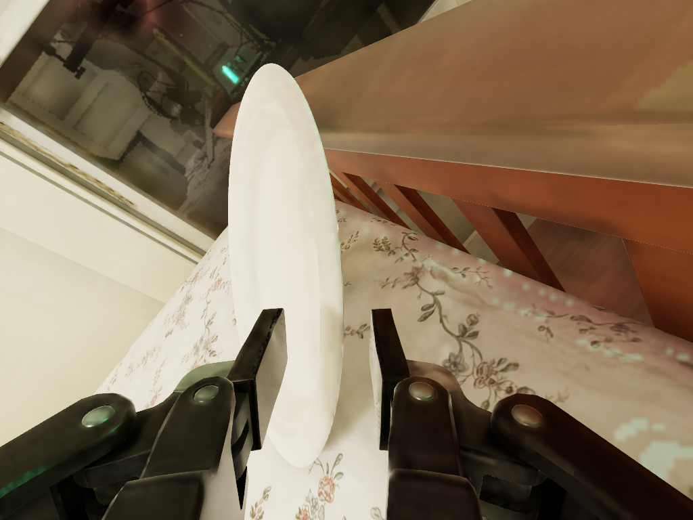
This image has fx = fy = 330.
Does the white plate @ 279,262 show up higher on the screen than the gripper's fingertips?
Yes.

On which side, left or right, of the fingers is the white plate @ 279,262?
Looks like left.

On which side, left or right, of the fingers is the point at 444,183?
Looks like right.

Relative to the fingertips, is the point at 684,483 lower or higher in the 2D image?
In the 2D image, the point at 684,483 appears lower than the fingertips.

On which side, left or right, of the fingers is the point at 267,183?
Looks like left.

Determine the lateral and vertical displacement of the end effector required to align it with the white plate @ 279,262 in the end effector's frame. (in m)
It's 0.043 meters left and 0.020 meters down in the gripper's frame.

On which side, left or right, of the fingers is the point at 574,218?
Looks like right.

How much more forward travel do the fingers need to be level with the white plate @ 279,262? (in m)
Roughly 0.134 meters.

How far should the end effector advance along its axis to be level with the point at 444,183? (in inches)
Something like 4.3 inches.

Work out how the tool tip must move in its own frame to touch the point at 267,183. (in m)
Using the gripper's own axes, the move from the fingertips to the point at 267,183 is 0.056 meters left, 0.035 meters up and 0.168 meters forward.

